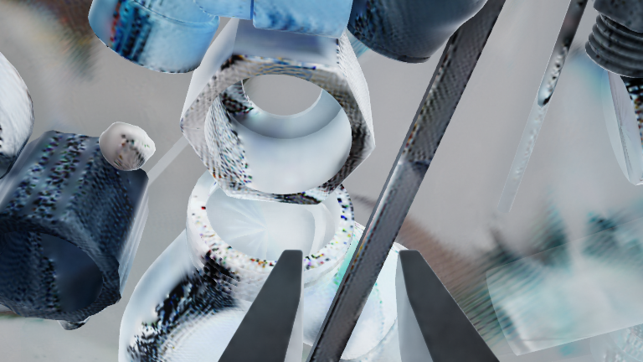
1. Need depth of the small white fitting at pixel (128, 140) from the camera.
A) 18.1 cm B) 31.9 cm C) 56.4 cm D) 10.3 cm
A
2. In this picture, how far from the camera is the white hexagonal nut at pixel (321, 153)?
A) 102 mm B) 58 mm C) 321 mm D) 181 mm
D
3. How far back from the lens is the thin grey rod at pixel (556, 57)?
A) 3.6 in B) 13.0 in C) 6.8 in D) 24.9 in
C
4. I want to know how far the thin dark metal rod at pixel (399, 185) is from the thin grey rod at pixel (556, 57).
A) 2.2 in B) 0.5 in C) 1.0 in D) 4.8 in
A
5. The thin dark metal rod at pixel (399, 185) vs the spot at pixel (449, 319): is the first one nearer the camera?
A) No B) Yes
A
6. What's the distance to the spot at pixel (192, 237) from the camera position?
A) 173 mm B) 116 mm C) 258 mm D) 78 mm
A
